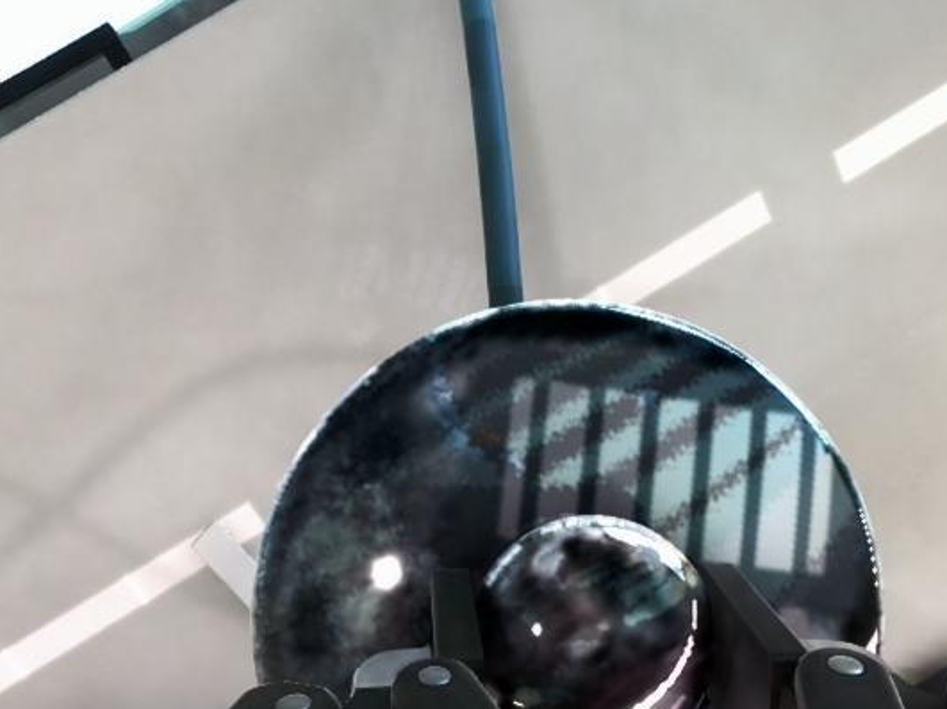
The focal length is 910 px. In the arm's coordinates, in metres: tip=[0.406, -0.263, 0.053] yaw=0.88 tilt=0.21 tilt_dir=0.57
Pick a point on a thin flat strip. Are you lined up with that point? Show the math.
Thin flat strip: pixel (222, 544)
Spot straight below the gripper: (424, 406)
Gap right in the image ≈ -0.069 m
Gap up in the image ≈ -0.041 m
Image right, in the arm's axes = (cos(yaw), sin(yaw)) = (cos(0.88), sin(0.88)) = (0.637, 0.771)
Image up, in the arm's axes = (-sin(yaw), cos(yaw)) = (-0.771, 0.637)
Move = gap right * image right + gap up * image up = -0.069 * (0.637, 0.771) + (-0.041) * (-0.771, 0.637) = (-0.012, -0.079) m
Goal = tip + move = (0.406, -0.263) + (-0.012, -0.079) = (0.394, -0.342) m
Length of the move = sqrt((-0.012)^2 + (-0.079)^2) = 0.080 m
Lined up (within 0.02 m)? 0.080 >= 0.02, so no
